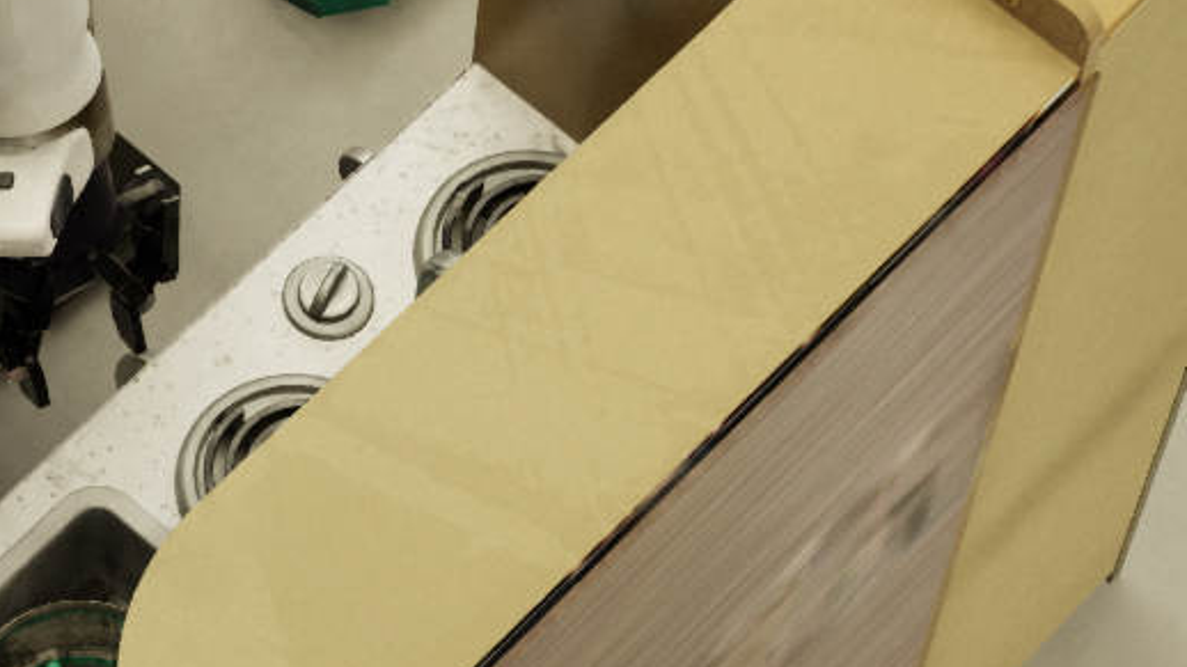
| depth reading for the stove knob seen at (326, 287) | 3.0 m |
